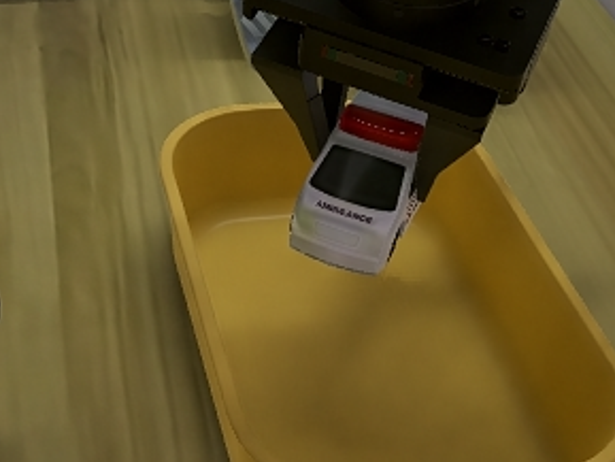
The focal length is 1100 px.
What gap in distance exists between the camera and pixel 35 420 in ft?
1.52

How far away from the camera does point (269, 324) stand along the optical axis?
1.706 ft

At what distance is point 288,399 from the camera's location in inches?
19.13

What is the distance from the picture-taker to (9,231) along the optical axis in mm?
551

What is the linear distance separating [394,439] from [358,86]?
0.17 m

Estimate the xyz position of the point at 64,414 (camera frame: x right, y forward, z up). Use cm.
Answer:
(-10.3, 46.7, -7.8)

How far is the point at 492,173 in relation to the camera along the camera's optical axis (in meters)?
0.53

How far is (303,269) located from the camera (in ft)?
1.81

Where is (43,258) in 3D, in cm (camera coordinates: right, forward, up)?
(-12.9, 53.9, -1.4)

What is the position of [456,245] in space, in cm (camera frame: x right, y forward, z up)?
(7.6, 56.6, -0.8)

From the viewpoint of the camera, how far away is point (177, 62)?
2.262 ft

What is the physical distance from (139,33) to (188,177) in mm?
202

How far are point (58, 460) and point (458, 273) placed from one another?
0.730 feet

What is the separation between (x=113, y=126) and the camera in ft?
2.07

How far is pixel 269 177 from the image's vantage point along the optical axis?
574 mm
